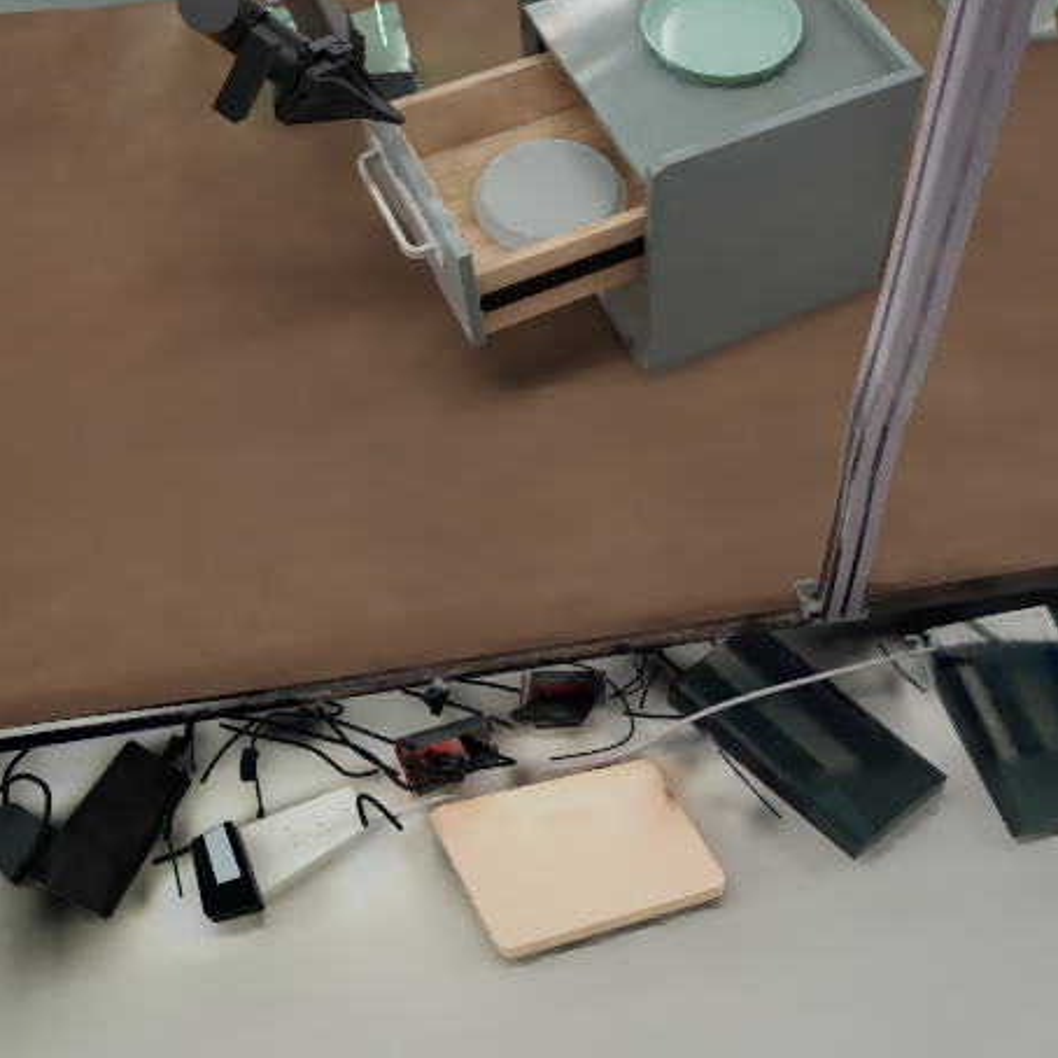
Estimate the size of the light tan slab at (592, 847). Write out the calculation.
Real size ~ 22.9 cm
Edges: (463, 886), (687, 819)
Size in pixels = sqrt((687 - 463)**2 + (886 - 819)**2) = 234 px
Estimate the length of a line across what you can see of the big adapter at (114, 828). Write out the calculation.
Real size ~ 8.8 cm
Edges: (77, 806), (149, 850)
Size in pixels = sqrt((149 - 77)**2 + (850 - 806)**2) = 84 px
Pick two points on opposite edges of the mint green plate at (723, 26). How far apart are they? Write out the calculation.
Real size ~ 18.3 cm
Edges: (643, 26), (801, 26)
Size in pixels = 801 - 643 = 158 px
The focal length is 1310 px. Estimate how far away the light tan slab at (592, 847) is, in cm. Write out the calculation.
Distance = focal length * real size / size in pixels = 1310 * 22.9 / 234 = 128.2 cm
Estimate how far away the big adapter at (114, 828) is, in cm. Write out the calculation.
Distance = focal length * real size / size in pixels = 1310 * 8.8 / 84 = 137.2 cm
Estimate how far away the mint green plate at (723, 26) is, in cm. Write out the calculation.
Distance = focal length * real size / size in pixels = 1310 * 18.3 / 158 = 151.7 cm
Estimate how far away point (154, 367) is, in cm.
164.7
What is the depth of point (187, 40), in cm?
196.5
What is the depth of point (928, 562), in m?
1.538
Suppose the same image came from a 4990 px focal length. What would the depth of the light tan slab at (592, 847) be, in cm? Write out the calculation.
Distance = focal length * real size / size in pixels = 4990 * 22.9 / 234 = 488.3 cm
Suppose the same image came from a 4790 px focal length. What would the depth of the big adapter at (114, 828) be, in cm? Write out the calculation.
Distance = focal length * real size / size in pixels = 4790 * 8.8 / 84 = 501.8 cm
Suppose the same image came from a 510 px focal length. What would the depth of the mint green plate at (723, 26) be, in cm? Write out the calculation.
Distance = focal length * real size / size in pixels = 510 * 18.3 / 158 = 59.1 cm
